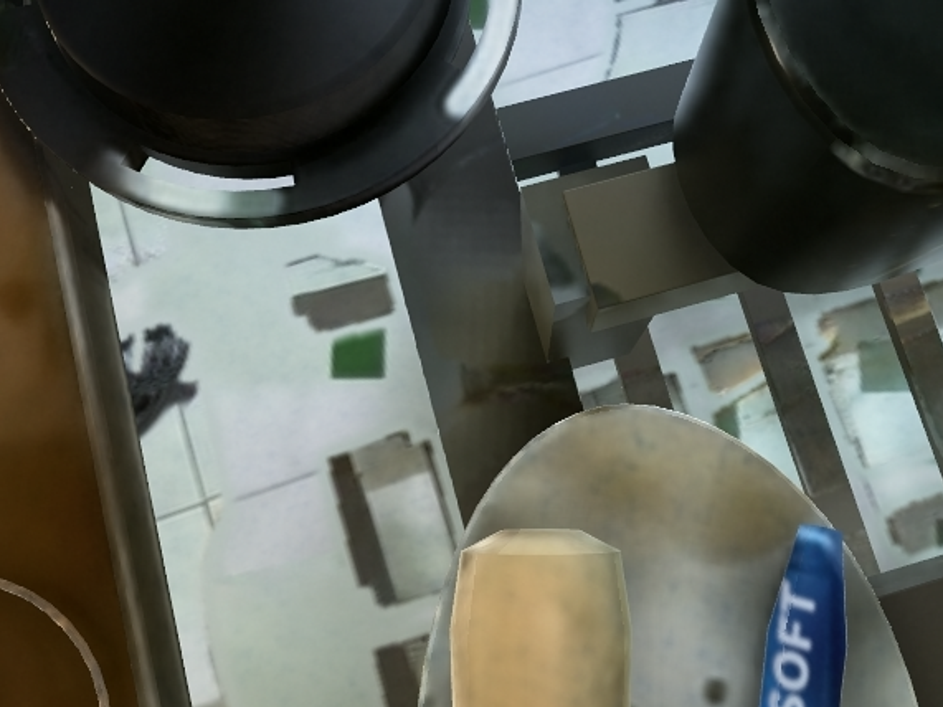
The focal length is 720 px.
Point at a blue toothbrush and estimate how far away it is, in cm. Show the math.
Location: (810, 650)
Edge pixels: (764, 656), (845, 665)
Size in pixels = √((845 − 764)² + (665 − 656)²) = 81 px
Actual size ≈ 1.1 cm
Distance = focal length × actual size ÷ size in pixels = 720 × 1.1 ÷ 81 = 9.8 cm
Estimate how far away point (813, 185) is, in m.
0.093
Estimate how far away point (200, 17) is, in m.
0.119
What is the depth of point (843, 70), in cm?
8.4
